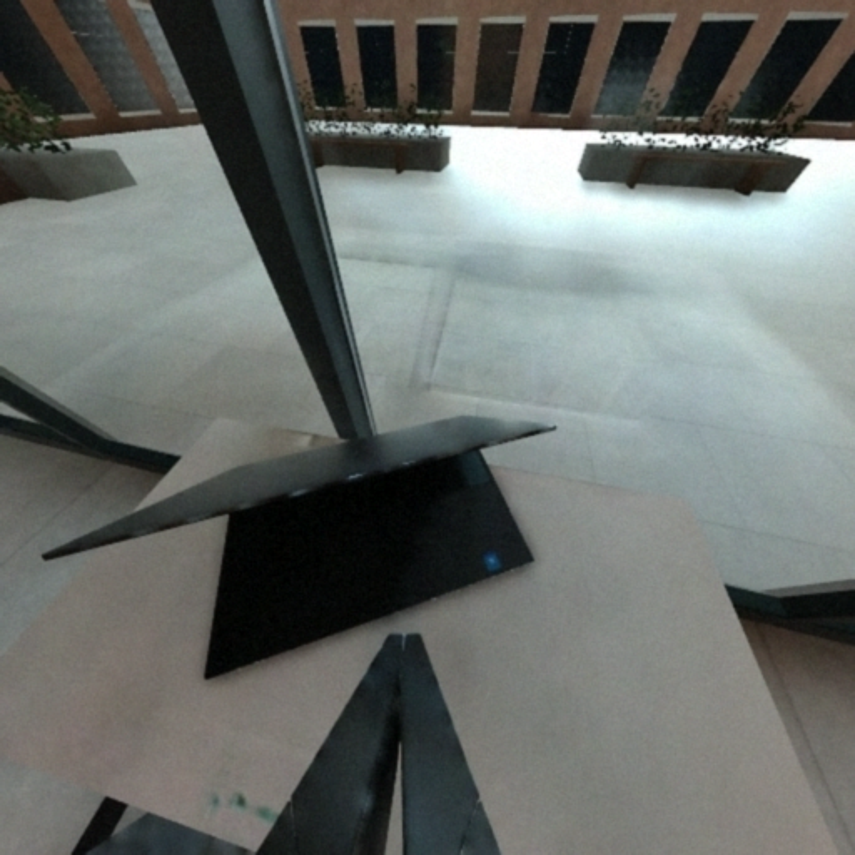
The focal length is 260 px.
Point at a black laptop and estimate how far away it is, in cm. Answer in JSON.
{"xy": [366, 551], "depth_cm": 33.5}
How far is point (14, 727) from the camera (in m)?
0.253
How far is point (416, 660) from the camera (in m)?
0.060
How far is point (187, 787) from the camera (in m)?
0.232
